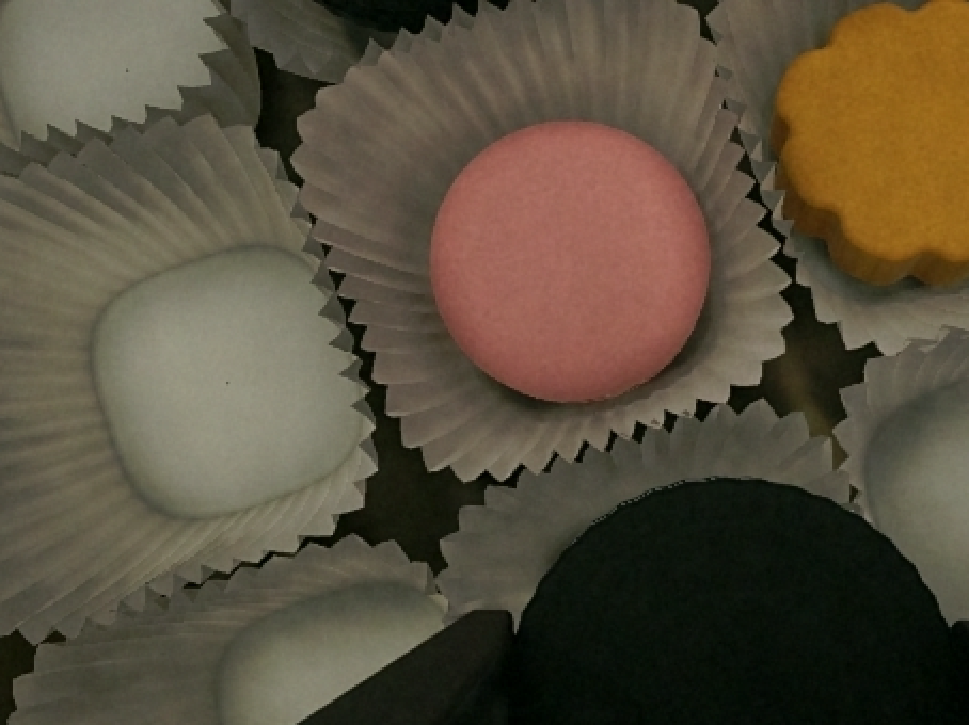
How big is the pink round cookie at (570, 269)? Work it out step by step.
Actual size ≈ 4.1 cm
Opposite edges: (570, 122), (570, 403)
Size in the image = 403 - 122 = 281 px
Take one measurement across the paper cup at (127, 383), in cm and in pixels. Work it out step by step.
Actual size ≈ 6.0 cm
Opposite edges: (44, 166), (204, 582)
Size in the image = √((204 - 44)² + (582 - 166)²) = 446 px
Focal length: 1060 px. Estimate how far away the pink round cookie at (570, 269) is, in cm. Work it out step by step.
Depth = focal length × actual size / size in the image = 1060 × 4.1 / 281 = 15.5 cm
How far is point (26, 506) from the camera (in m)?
0.151
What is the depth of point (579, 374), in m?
0.152
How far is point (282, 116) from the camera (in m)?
0.173
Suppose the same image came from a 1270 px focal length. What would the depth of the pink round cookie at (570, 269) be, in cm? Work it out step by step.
Depth = focal length × actual size / size in the image = 1270 × 4.1 / 281 = 18.5 cm
